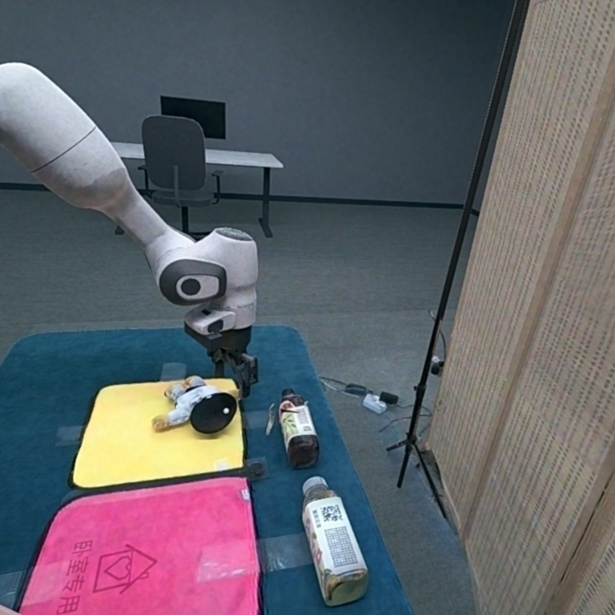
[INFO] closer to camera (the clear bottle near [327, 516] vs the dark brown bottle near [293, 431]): The clear bottle
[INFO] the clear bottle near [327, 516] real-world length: 0.170 metres
